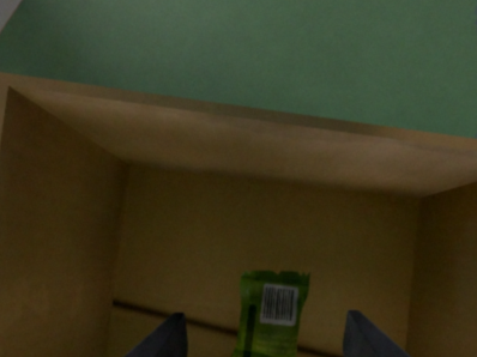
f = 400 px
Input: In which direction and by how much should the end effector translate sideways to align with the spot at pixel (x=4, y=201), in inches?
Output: Left: 2.6 inches.
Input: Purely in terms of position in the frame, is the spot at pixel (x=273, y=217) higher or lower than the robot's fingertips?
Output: Higher.
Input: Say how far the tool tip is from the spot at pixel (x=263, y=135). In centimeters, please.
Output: 5.5 centimeters.
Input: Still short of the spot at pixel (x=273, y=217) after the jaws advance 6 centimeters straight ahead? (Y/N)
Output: Y.
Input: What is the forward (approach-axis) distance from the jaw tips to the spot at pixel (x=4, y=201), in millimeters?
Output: 7 millimeters.
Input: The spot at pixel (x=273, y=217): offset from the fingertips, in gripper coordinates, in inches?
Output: Right: 0.1 inches / down: 0.4 inches / forward: 3.4 inches.
